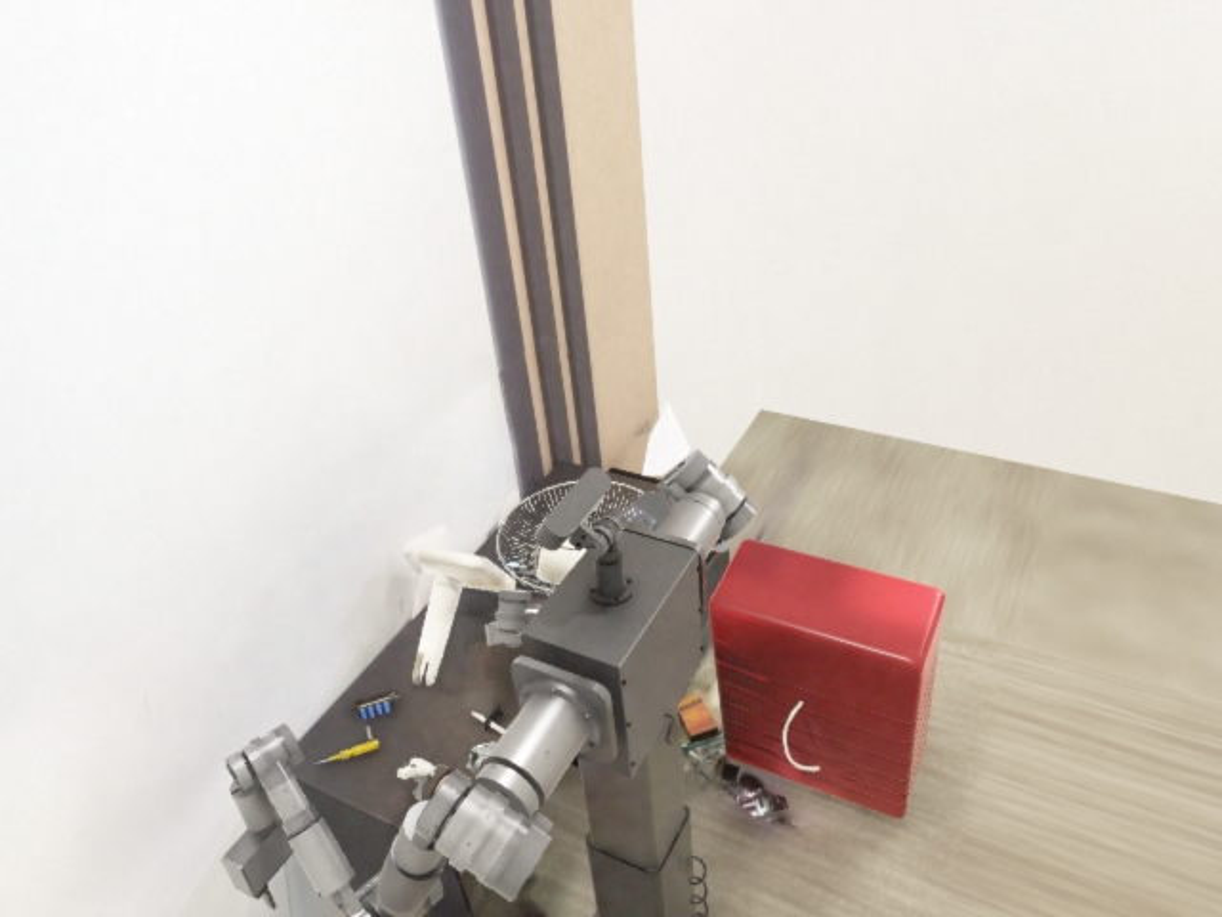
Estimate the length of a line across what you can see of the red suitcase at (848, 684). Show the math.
Real span ≈ 53.8 cm
Edge pixels: (714, 650), (930, 706)
Apparent span = sqrt((930 - 714)^2 + (706 - 650)^2) = 223 px
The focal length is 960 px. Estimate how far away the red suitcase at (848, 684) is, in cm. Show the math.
Distance from the camera = focal length * real span / apparent span = 960 * 53.8 / 223 = 231.6 cm
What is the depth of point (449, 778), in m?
1.272
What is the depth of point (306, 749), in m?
1.989
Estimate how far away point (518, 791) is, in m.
1.288
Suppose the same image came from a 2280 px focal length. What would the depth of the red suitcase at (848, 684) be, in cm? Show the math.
Distance from the camera = focal length * real span / apparent span = 2280 * 53.8 / 223 = 550.1 cm
